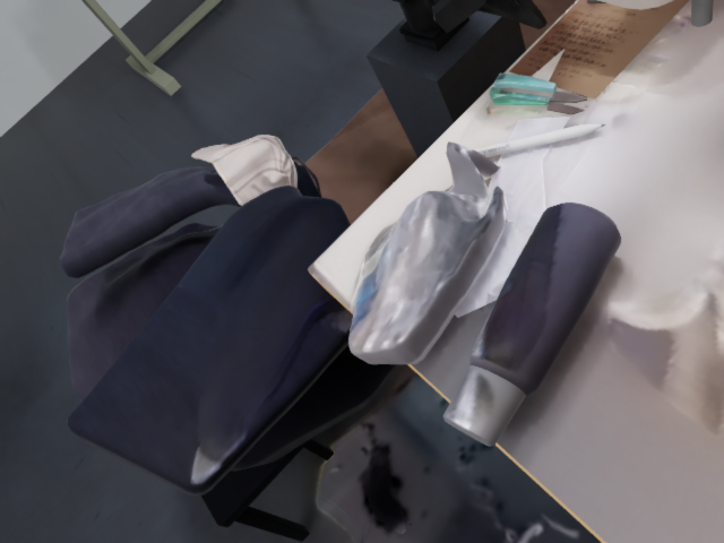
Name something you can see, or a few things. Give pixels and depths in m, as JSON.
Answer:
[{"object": "dark purple cylinder", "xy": [510, 367], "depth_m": 0.384}, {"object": "brown paper sheet", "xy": [583, 36], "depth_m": 0.602}, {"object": "turquoise thread snips", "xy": [507, 100], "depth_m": 0.599}]

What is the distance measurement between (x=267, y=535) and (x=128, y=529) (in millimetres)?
416

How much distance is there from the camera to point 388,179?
40.52 inches

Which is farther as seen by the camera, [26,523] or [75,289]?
[26,523]

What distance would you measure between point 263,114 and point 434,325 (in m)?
1.864

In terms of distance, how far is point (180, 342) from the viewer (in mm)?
657

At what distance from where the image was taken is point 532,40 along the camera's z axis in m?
1.058

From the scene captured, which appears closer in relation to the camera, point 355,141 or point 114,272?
point 114,272

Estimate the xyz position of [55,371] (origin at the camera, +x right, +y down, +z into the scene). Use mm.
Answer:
(-1012, 331, 1872)

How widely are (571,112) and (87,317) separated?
30.85 inches

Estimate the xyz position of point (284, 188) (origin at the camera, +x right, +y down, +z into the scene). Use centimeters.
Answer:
(-9.9, -10.6, 72.1)

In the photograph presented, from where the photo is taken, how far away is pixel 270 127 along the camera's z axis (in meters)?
2.091

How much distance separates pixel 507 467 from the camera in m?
1.127

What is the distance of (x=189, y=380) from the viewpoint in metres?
0.639

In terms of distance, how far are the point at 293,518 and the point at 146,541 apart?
16.23 inches

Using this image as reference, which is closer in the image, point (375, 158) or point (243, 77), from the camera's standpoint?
point (375, 158)

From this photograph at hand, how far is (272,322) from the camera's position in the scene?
631mm

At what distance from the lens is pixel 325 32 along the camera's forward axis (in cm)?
228.0
